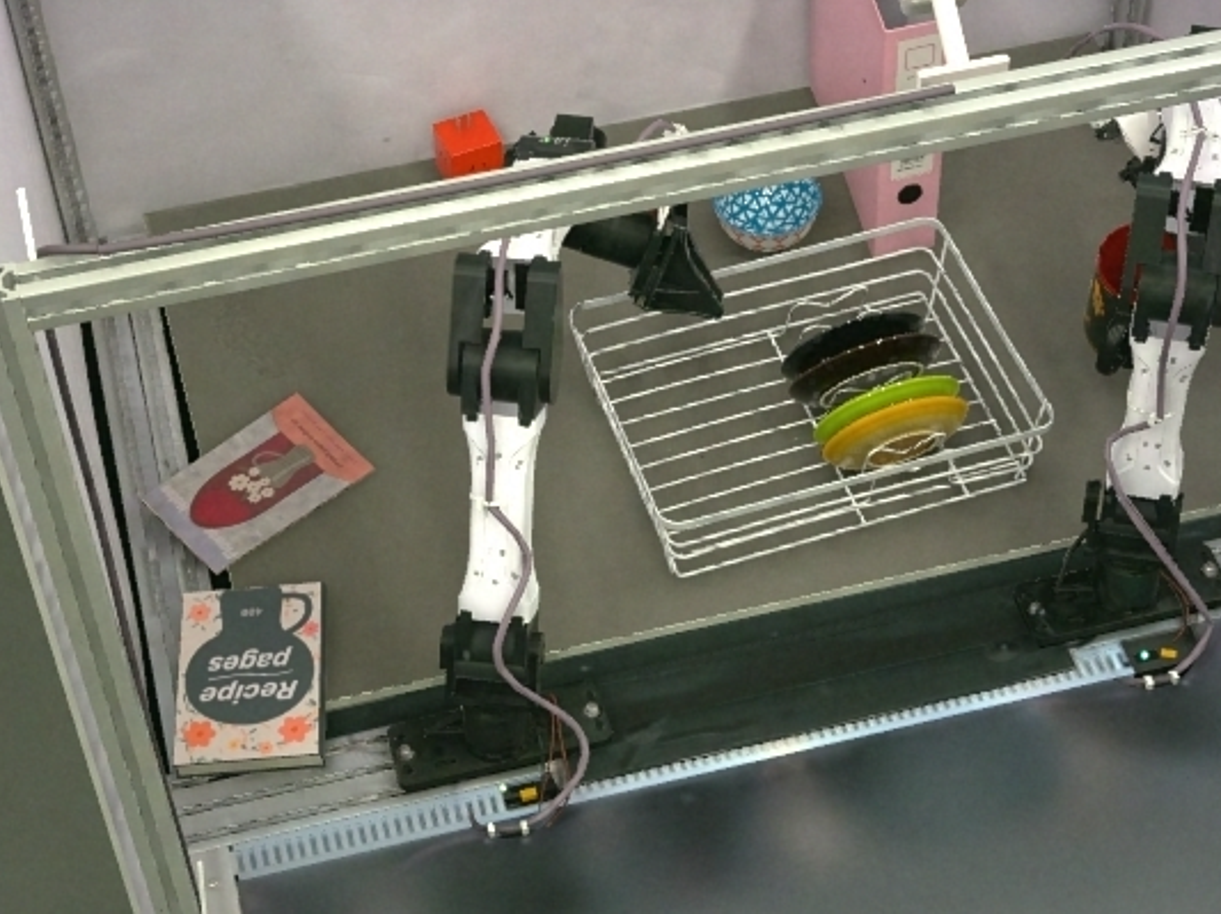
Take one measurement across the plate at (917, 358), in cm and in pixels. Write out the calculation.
Physical span ≈ 15.8 cm
Edges: (791, 398), (941, 341)
Apparent span = √((941 - 791)² + (398 - 341)²) = 160 px
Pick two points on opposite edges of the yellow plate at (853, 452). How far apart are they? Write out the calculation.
Physical span ≈ 14.7 cm
Edges: (827, 461), (968, 404)
Apparent span = √((968 - 827)² + (461 - 404)²) = 152 px
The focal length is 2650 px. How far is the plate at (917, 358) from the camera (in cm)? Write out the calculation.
Depth = focal length · physical span / apparent span = 2650 · 15.8 / 160 = 261.7 cm
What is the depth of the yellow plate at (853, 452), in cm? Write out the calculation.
Depth = focal length · physical span / apparent span = 2650 · 14.7 / 152 = 256.3 cm
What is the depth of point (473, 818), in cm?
238.7
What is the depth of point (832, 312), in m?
2.793
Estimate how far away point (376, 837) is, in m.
2.379
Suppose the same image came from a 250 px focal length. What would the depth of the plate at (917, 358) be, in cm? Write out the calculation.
Depth = focal length · physical span / apparent span = 250 · 15.8 / 160 = 24.7 cm
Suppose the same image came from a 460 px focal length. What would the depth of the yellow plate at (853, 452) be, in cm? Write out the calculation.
Depth = focal length · physical span / apparent span = 460 · 14.7 / 152 = 44.5 cm
